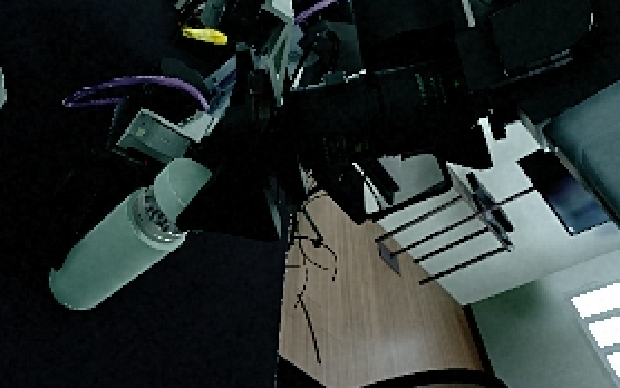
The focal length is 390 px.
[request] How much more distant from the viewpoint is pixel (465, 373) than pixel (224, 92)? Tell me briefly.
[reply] Something like 57.0 centimetres.
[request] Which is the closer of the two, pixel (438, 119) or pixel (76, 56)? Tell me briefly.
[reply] Going with pixel (438, 119).
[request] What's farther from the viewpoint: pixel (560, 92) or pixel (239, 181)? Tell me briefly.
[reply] The more distant is pixel (239, 181).
